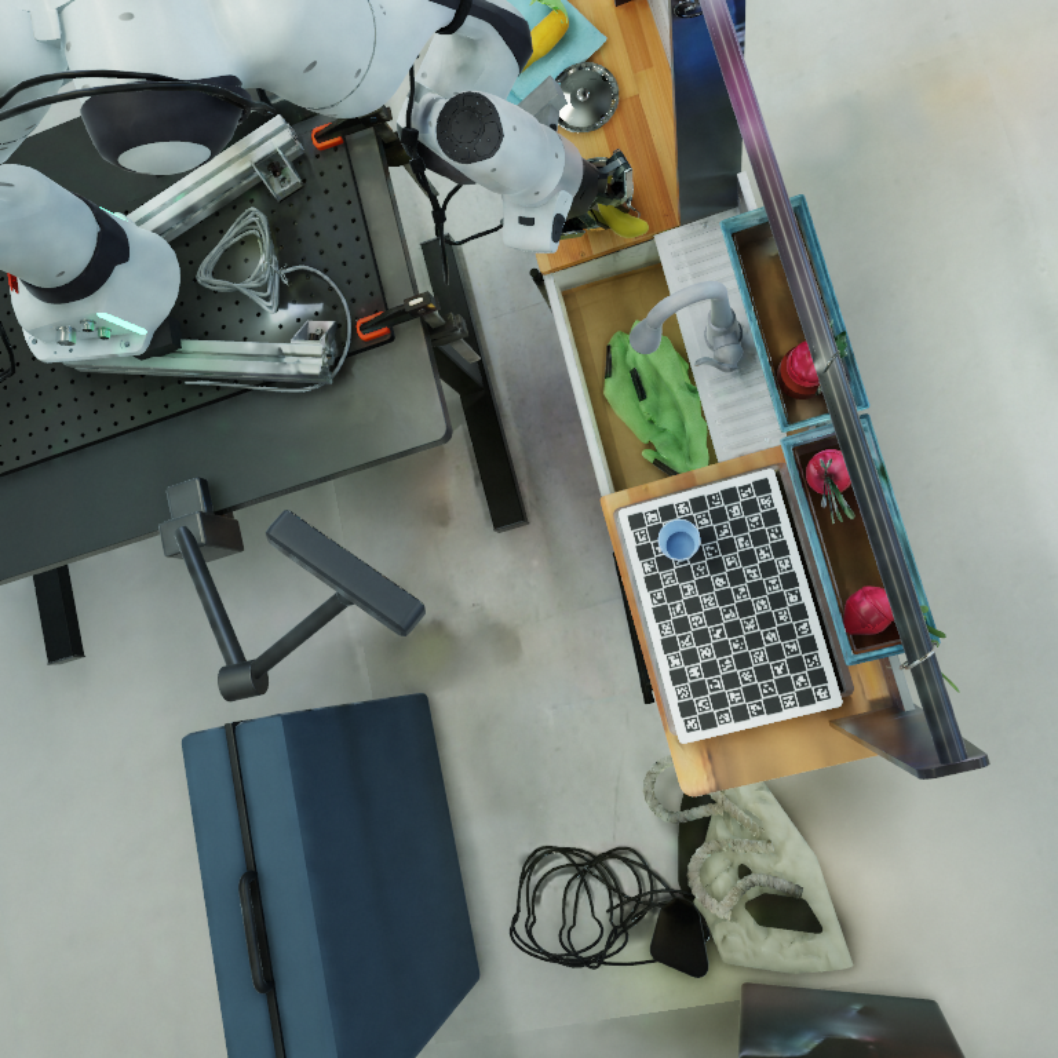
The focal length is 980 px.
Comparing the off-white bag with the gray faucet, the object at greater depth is the off-white bag.
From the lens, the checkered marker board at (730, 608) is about 1.2 metres away.
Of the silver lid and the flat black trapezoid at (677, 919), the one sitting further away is the flat black trapezoid.
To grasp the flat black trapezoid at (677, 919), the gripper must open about 0.1 metres.
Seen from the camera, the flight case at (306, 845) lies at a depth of 1.3 metres.
